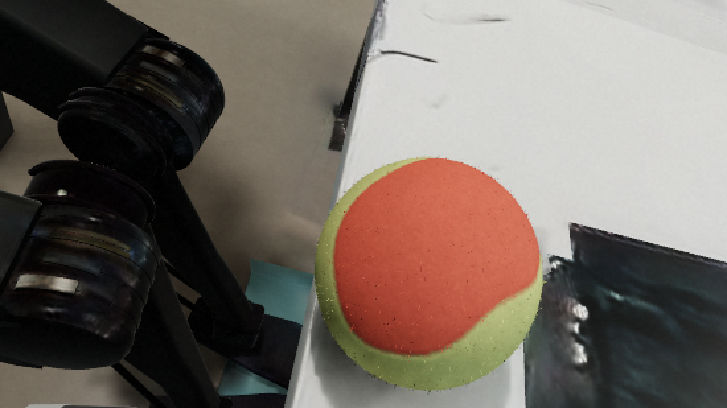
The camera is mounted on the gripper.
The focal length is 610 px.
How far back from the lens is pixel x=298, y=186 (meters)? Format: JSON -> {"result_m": 1.130}
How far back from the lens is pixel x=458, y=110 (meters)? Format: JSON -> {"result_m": 0.268}
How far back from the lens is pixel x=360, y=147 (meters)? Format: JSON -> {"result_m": 0.243}
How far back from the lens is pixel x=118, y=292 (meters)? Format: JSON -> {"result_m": 0.427}
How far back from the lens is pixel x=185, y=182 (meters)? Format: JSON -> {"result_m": 1.078}
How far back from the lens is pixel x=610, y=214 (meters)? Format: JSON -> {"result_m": 0.258}
